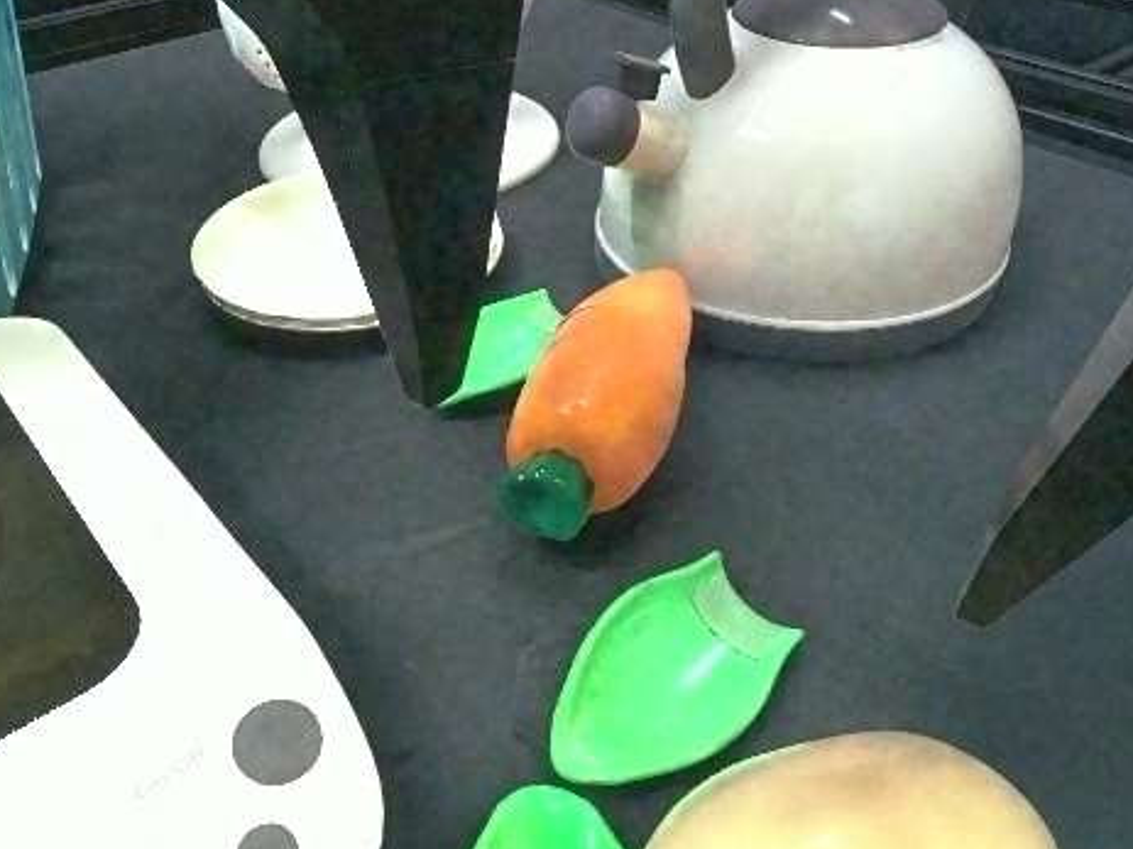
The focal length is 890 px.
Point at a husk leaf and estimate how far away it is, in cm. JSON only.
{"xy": [693, 637], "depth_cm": 18.0}
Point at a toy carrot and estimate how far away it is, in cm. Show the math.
Location: (630, 385)
Opposite edges: (519, 396), (662, 454)
Apparent size = sqrt((662 - 519)**2 + (454 - 396)**2) = 154 px
Physical size ~ 3.5 cm
Depth = focal length * physical size / apparent size = 890 * 3.5 / 154 = 20.2 cm
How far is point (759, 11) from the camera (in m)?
0.236
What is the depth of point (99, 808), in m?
0.127
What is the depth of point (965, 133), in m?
0.224
